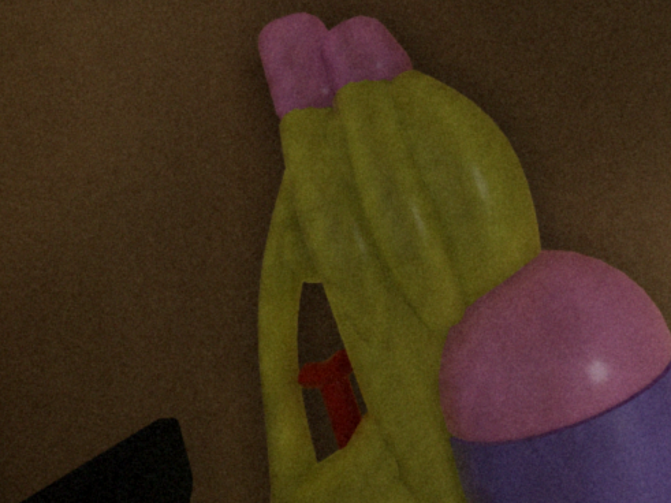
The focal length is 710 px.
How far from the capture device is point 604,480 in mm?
87

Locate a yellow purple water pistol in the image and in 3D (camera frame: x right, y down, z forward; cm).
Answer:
(532, 428), at (2.6, 2.3, 9.0)

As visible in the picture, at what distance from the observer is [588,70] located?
0.370ft

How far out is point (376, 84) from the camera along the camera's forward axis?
0.10 metres

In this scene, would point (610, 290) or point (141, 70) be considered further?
point (141, 70)

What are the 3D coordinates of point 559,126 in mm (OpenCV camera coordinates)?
(38, -21, 116)

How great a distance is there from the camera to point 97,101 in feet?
0.44

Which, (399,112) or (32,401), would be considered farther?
(32,401)

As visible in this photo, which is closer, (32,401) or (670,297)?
(670,297)

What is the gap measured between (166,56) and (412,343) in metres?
0.07

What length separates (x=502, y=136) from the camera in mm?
102

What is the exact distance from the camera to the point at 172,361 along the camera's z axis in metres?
0.14

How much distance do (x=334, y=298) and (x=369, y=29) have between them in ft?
0.13

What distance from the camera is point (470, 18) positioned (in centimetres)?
11.5

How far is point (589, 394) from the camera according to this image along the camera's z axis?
0.09 meters

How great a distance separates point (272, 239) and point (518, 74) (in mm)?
49

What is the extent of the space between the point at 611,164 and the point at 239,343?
0.08 metres

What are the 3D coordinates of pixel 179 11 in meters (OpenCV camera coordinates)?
(-0.026, -0.041, 0.126)
